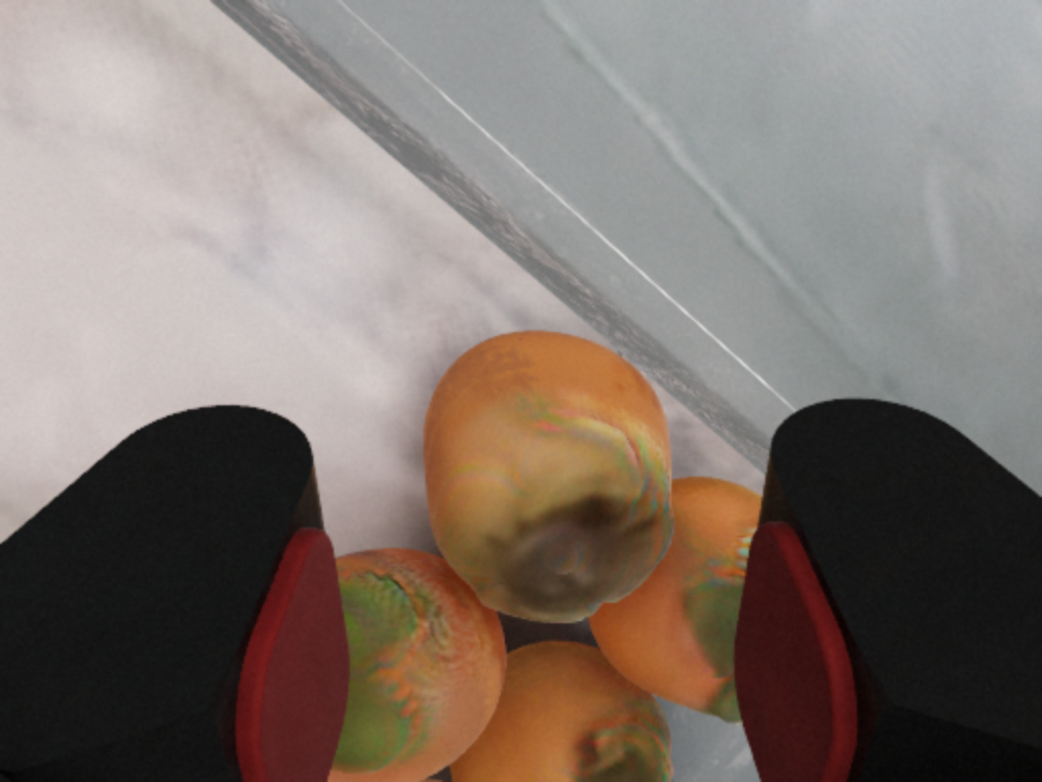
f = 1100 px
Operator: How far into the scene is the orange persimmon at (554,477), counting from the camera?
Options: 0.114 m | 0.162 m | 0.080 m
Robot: 0.162 m
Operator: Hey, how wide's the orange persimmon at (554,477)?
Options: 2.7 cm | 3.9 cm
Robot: 3.9 cm
